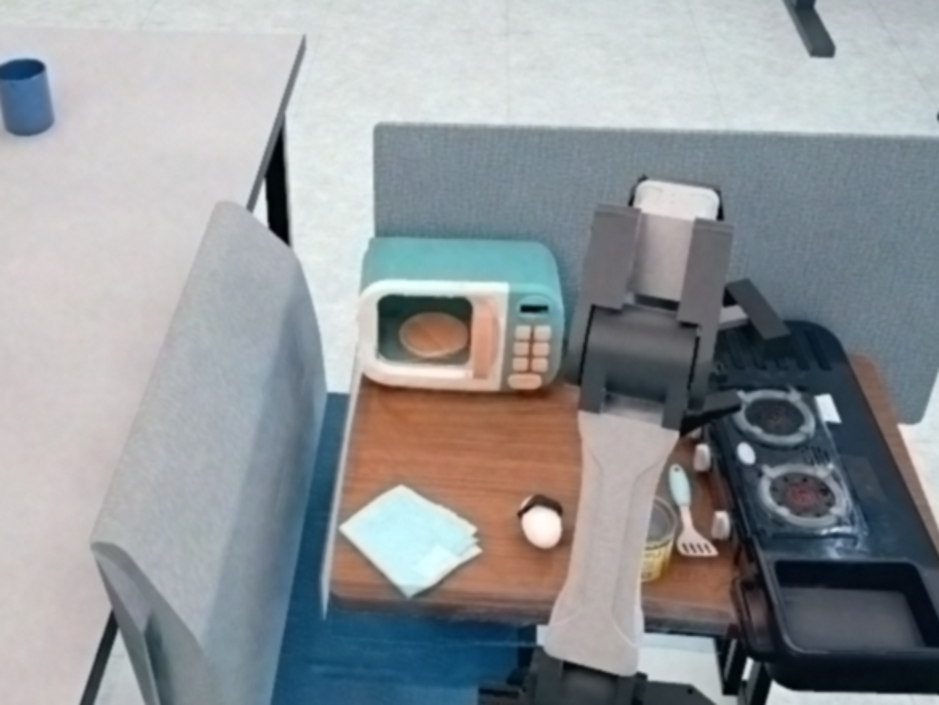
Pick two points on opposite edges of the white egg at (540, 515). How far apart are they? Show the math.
True span ≈ 4.8 cm
Opposite edges: (540, 495), (540, 545)
Apparent span = 545 - 495 = 50 px
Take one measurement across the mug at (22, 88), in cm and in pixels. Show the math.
True span ≈ 12.3 cm
Opposite edges: (16, 59), (32, 136)
Apparent span = √((32 - 16)² + (136 - 59)²) = 79 px
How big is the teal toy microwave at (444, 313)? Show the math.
True span ≈ 22.2 cm
Opposite edges: (358, 311), (564, 317)
Apparent span = √((564 - 358)² + (317 - 311)²) = 206 px
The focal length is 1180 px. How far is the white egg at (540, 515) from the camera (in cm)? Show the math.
Depth = focal length × true span / apparent span = 1180 × 4.8 / 50 = 113.3 cm
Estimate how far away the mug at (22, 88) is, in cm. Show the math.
Depth = focal length × true span / apparent span = 1180 × 12.3 / 79 = 183.7 cm
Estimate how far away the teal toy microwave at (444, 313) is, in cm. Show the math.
Depth = focal length × true span / apparent span = 1180 × 22.2 / 206 = 127.2 cm
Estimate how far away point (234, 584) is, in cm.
110.4
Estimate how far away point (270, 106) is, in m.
1.86
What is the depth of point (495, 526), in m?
1.18
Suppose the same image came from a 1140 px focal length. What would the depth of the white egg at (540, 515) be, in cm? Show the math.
Depth = focal length × true span / apparent span = 1140 × 4.8 / 50 = 109.4 cm
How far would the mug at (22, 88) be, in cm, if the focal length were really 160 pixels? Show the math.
Depth = focal length × true span / apparent span = 160 × 12.3 / 79 = 24.9 cm
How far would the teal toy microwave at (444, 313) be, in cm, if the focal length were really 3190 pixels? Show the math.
Depth = focal length × true span / apparent span = 3190 × 22.2 / 206 = 343.8 cm
